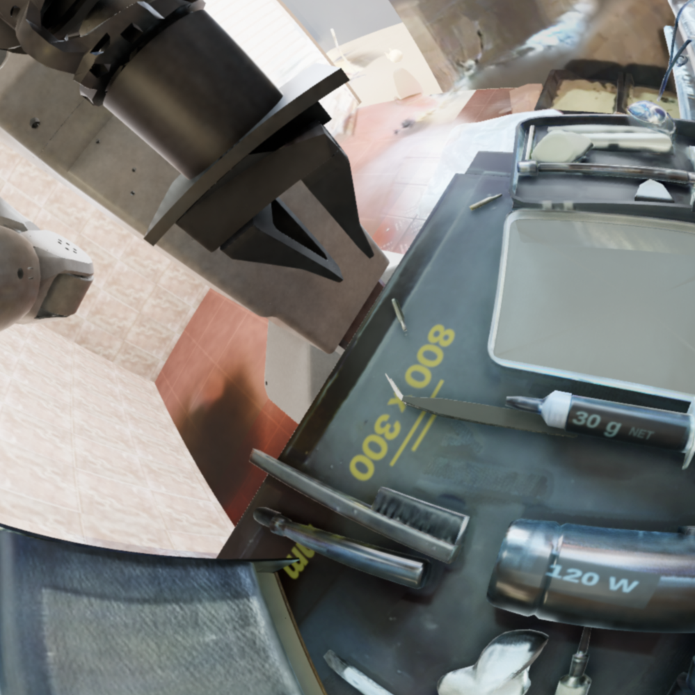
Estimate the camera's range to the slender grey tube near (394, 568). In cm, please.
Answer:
14.6 cm.
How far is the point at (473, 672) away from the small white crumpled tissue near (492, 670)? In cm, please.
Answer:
1.4 cm.
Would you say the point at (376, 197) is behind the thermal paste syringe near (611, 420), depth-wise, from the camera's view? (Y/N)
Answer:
Y.
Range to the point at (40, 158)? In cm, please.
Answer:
16.4 cm.
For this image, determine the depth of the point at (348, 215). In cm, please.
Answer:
15.1 cm.
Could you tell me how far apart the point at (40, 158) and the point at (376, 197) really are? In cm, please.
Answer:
162.0 cm.
